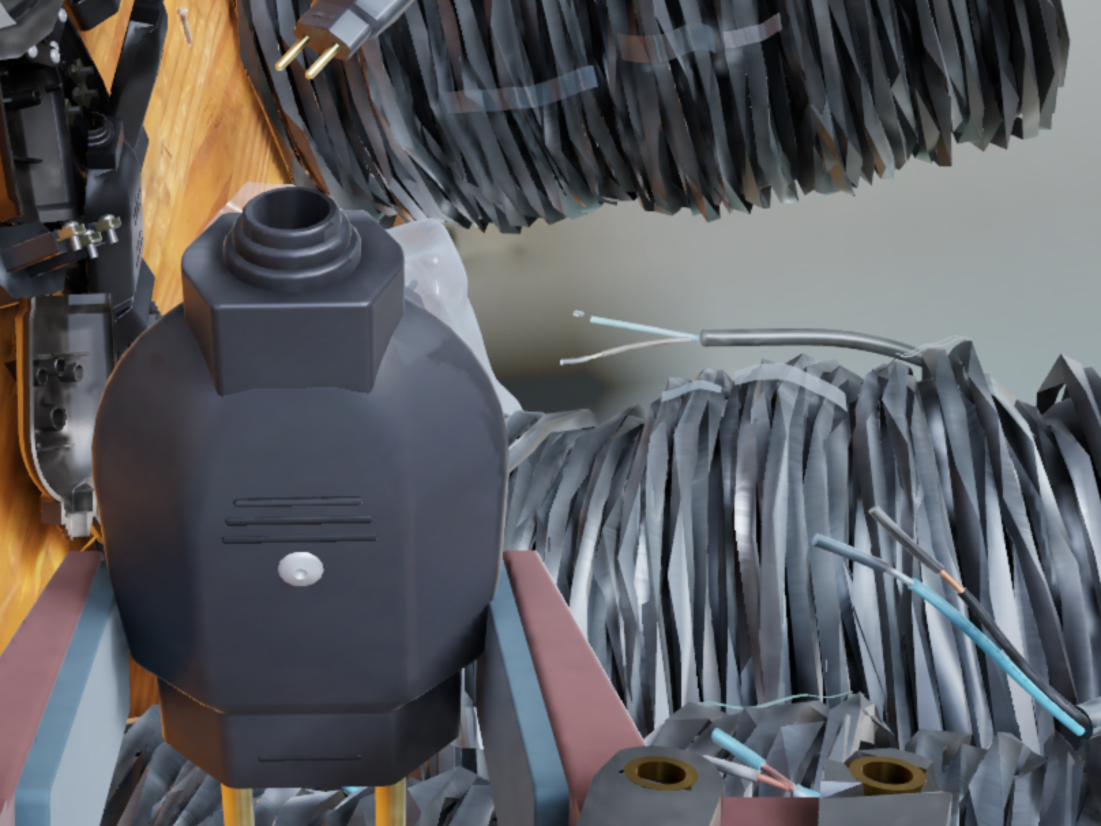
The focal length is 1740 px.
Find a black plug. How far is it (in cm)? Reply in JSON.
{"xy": [320, 431], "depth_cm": 17.2}
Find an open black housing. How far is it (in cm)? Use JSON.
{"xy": [60, 445], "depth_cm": 53.8}
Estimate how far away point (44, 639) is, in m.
0.18
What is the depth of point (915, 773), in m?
0.14
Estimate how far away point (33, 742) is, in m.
0.16
